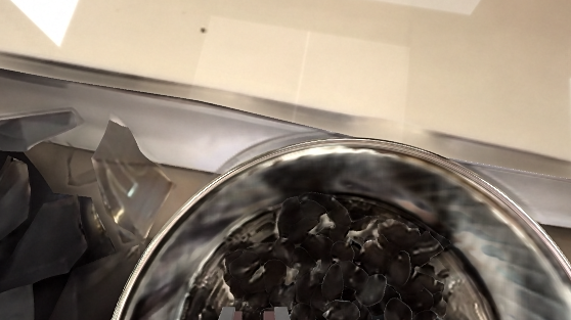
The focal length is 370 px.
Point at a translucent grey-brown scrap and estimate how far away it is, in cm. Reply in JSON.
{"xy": [122, 161], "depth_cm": 21.3}
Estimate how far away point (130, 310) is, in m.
0.16
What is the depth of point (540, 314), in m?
0.17
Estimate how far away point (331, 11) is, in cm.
26.2
